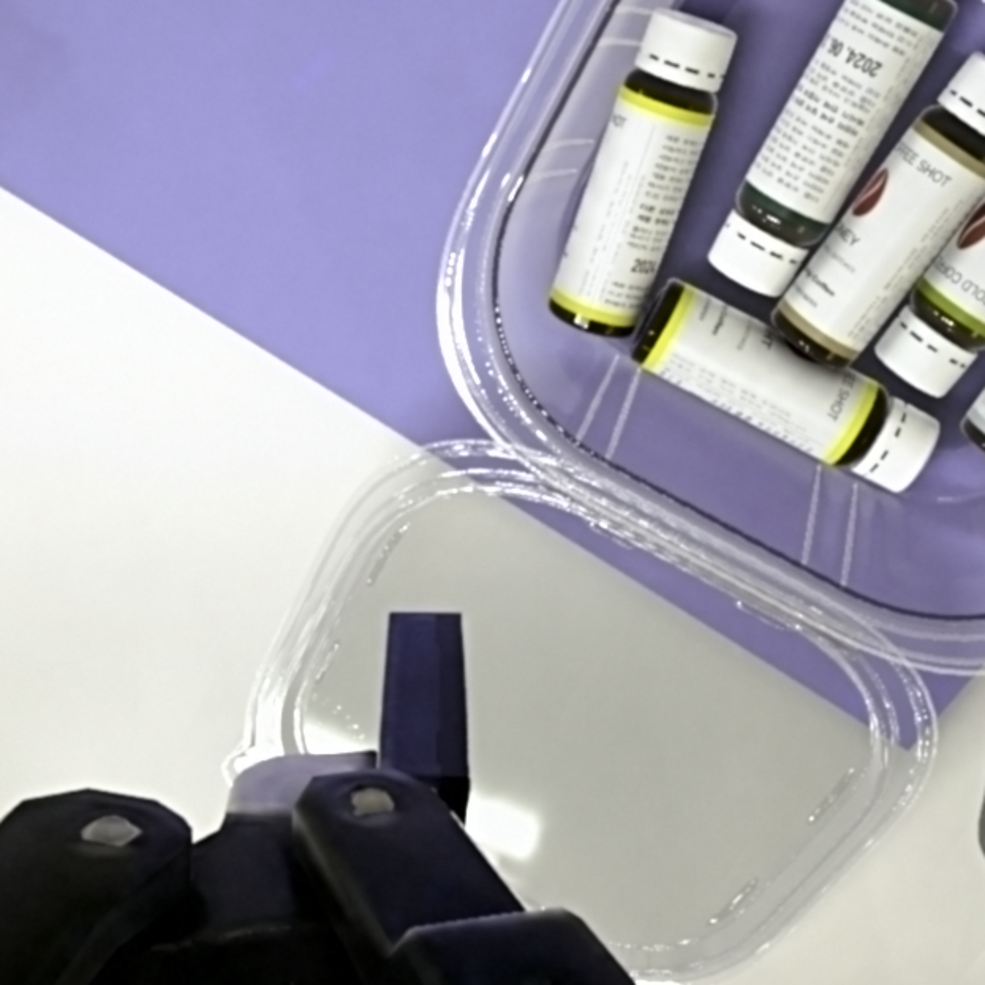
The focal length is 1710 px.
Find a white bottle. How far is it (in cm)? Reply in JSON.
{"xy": [843, 98], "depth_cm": 40.0}
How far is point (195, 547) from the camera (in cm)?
51.1
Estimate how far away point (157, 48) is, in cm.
45.4
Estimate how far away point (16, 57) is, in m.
0.462
